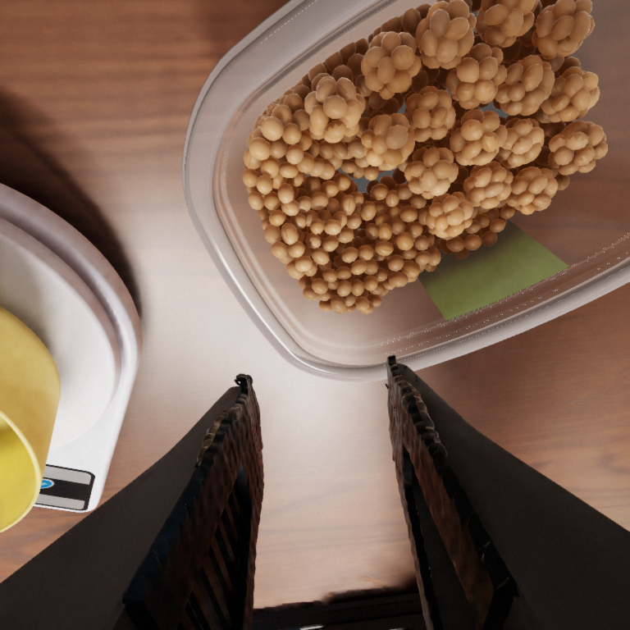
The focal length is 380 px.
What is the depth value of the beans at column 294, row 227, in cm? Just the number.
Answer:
14.4
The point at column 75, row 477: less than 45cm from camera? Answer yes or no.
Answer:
yes
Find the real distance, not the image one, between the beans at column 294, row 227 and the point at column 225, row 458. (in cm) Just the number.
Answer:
9.7
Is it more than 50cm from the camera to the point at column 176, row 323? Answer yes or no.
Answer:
no
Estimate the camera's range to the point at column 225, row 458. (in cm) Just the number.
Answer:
6.6
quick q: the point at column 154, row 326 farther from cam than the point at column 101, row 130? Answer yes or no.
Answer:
yes
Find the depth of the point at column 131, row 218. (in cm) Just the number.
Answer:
18.1
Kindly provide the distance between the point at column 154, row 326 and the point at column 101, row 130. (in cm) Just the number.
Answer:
9.9
